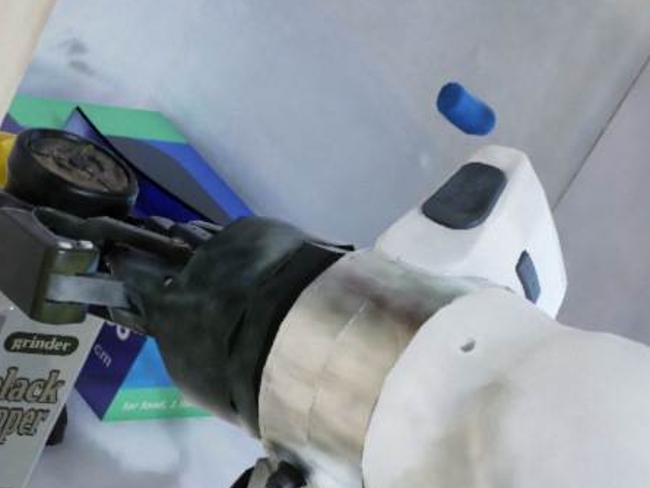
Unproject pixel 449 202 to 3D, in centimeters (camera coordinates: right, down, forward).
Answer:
(4.1, -1.4, 54.7)

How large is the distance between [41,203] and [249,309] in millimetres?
128

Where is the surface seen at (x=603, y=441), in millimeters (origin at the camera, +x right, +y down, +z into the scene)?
(74, 52, 445)

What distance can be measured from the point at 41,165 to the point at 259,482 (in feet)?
0.530

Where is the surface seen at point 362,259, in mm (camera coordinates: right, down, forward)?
(12, 5, 526)

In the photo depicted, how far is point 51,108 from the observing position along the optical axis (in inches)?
36.64

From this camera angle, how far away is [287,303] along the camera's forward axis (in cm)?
53.3

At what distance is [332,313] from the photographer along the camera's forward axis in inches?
20.10

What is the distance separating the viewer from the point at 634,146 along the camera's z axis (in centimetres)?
79.2

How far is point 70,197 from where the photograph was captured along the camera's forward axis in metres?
0.627

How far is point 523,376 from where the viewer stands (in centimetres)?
47.0

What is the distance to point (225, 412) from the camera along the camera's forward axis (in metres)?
0.561

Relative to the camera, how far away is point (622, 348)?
47.5 cm

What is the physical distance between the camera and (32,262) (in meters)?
0.559
